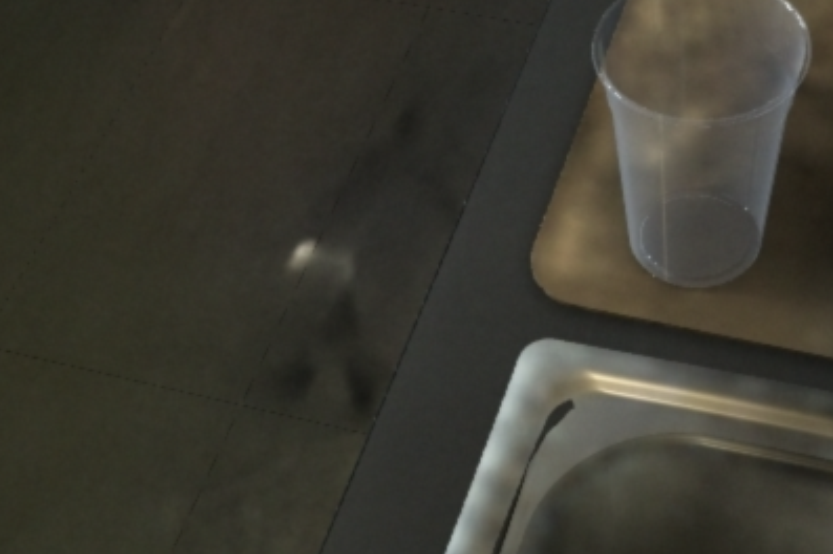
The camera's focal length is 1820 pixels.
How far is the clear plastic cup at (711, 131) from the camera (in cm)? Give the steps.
Actual size ≈ 7.4 cm
Endpoints: (608, 104), (780, 150)
Size in pixels = √((780 − 608)² + (150 − 104)²) = 178 px
Depth = focal length × actual size ÷ size in pixels = 1820 × 7.4 ÷ 178 = 75.7 cm
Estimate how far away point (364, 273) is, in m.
1.94
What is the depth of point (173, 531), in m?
1.76
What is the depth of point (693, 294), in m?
0.80
